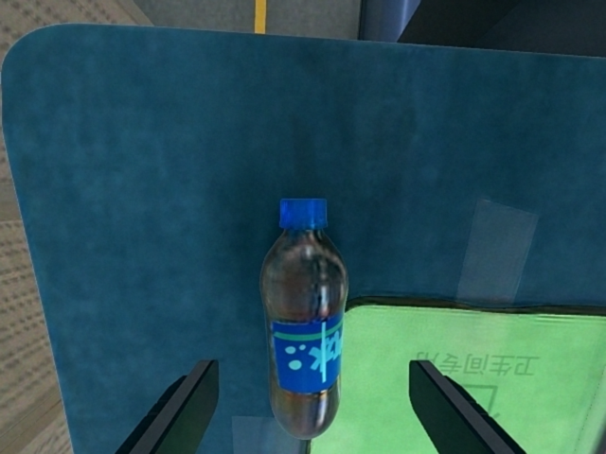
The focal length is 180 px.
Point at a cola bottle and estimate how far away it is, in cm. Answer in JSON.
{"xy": [306, 311], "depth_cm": 9.4}
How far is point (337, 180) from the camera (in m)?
0.140
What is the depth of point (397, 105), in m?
0.132
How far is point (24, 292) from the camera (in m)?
0.380
